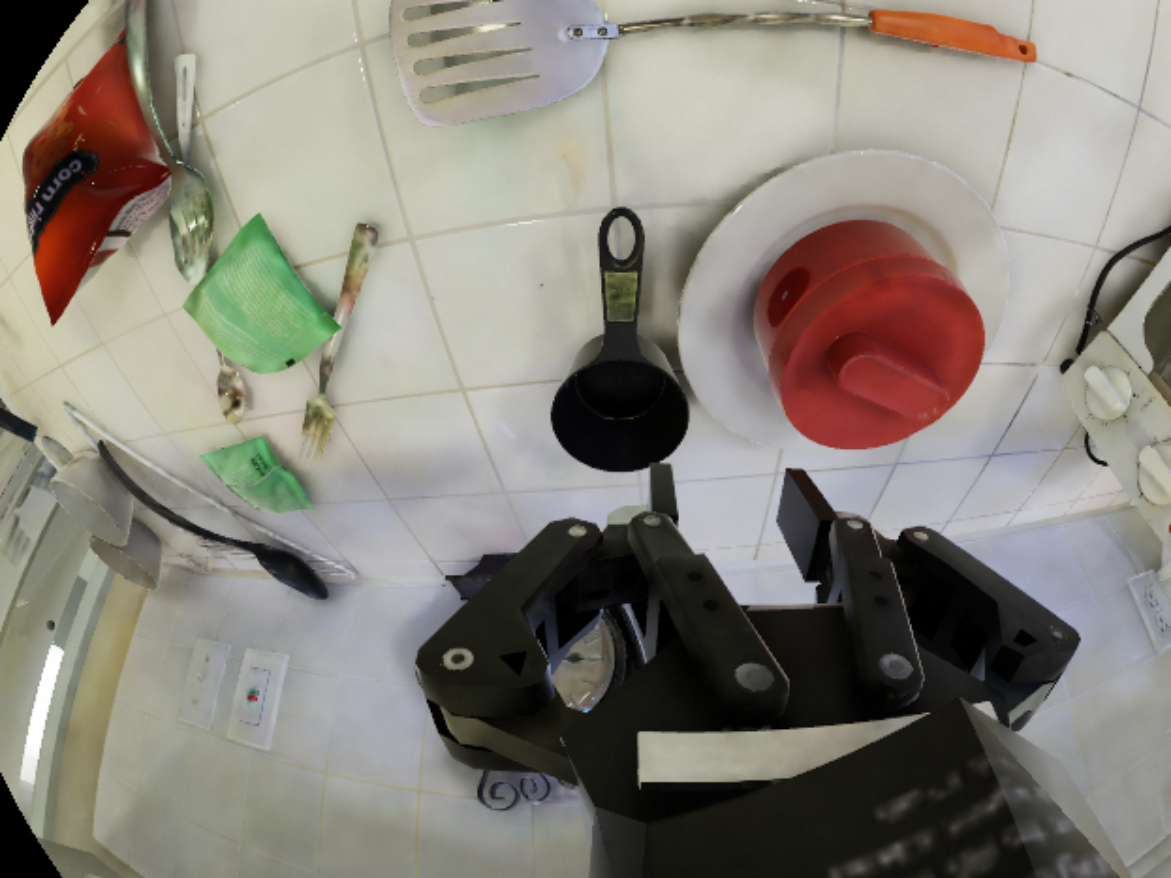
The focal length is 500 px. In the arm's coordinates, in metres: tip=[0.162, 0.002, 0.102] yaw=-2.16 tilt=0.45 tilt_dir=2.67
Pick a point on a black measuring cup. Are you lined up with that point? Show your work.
Black measuring cup: at (645, 408)
Going straight down, the gripper lands at: (689, 305)
Error right in the image ≈ -0.017 m
Error up in the image ≈ -0.095 m
Image right, in the arm's axes = (cos(yaw), sin(yaw)) = (cos(-2.16), sin(-2.16)) = (-0.556, -0.831)
Image up, in the arm's axes = (-sin(yaw), cos(yaw)) = (0.831, -0.556)
Move = error right × image right + error up × image up = -0.017 × (-0.556, -0.831) + (-0.095) × (0.831, -0.556) = (-0.069, 0.067) m
Target = tip + move = (0.162, 0.002) + (-0.069, 0.067) = (0.093, 0.069) m
Length of the move = √((-0.069)² + 0.067²) = 0.096 m
Lined up (within 0.02 m)? 0.096 ≥ 0.02, so no
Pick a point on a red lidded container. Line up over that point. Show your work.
Red lidded container: at (886, 329)
Going straight down, the gripper lands at: (689, 305)
Error right in the image ≈ 0.090 m
Error up in the image ≈ 0.020 m, after correcting for the viewing angle (in raw pixels, the point is below the landing spot)
Image right, in the arm's axes = (cos(yaw), sin(yaw)) = (cos(-2.16), sin(-2.16)) = (-0.556, -0.831)
Image up, in the arm's axes = (-sin(yaw), cos(yaw)) = (0.831, -0.556)
Move = error right × image right + error up × image up = 0.090 × (-0.556, -0.831) + 0.020 × (0.831, -0.556) = (-0.033, -0.086) m
Target = tip + move = (0.162, 0.002) + (-0.033, -0.086) = (0.129, -0.084) m
Length of the move = √((-0.033)² + (-0.086)²) = 0.092 m
Lined up before the move (within 0.02 m)? 0.092 ≥ 0.02, so no
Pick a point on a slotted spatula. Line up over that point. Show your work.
Slotted spatula: at (532, 2)
Going straight down, the gripper lands at: (689, 305)
Error right in the image ≈ -0.077 m
Error up in the image ≈ 0.149 m
Image right, in the arm's axes = (cos(yaw), sin(yaw)) = (cos(-2.16), sin(-2.16)) = (-0.556, -0.831)
Image up, in the arm's axes = (-sin(yaw), cos(yaw)) = (0.831, -0.556)
Move = error right × image right + error up × image up = -0.077 × (-0.556, -0.831) + 0.149 × (0.831, -0.556) = (0.167, -0.019) m
Target = tip + move = (0.162, 0.002) + (0.167, -0.019) = (0.329, -0.017) m
Length of the move = √(0.167² + (-0.019)²) = 0.168 m
Lined up before the move (within 0.02 m)? 0.168 ≥ 0.02, so no
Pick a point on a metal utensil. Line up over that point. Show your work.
Metal utensil: at (185, 202)
Going straight down, the gripper lands at: (689, 305)
Error right in the image ≈ -0.292 m
Error up in the image ≈ 0.088 m
Image right, in the arm's axes = (cos(yaw), sin(yaw)) = (cos(-2.16), sin(-2.16)) = (-0.556, -0.831)
Image up, in the arm's axes = (-sin(yaw), cos(yaw)) = (0.831, -0.556)
Move = error right × image right + error up × image up = -0.292 × (-0.556, -0.831) + 0.088 × (0.831, -0.556) = (0.235, 0.194) m
Target = tip + move = (0.162, 0.002) + (0.235, 0.194) = (0.397, 0.196) m
Length of the move = √(0.235² + 0.194²) = 0.305 m
Lined up before the move (within 0.02 m)? 0.305 ≥ 0.02, so no
